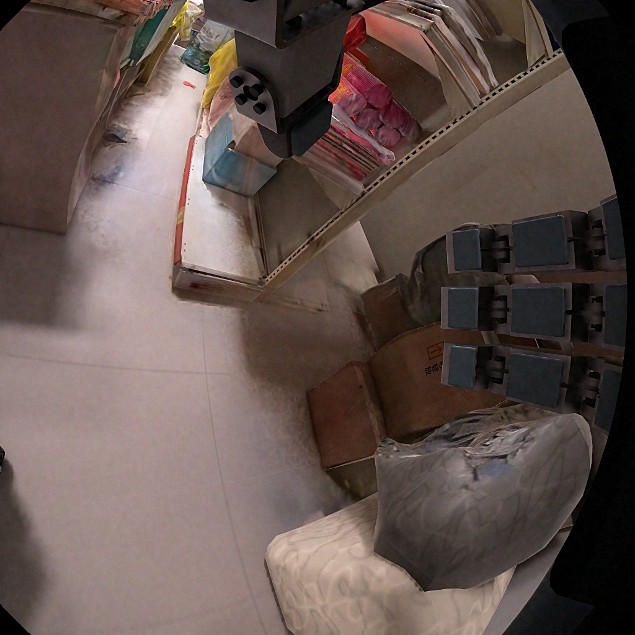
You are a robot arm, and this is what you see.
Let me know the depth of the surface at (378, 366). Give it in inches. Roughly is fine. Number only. 41
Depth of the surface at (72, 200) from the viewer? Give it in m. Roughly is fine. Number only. 0.73
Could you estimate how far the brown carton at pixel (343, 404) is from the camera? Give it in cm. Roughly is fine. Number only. 103
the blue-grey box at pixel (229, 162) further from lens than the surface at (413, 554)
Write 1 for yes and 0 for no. 1
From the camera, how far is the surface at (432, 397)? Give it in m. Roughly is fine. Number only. 0.84
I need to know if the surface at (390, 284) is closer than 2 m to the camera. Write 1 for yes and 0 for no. 1
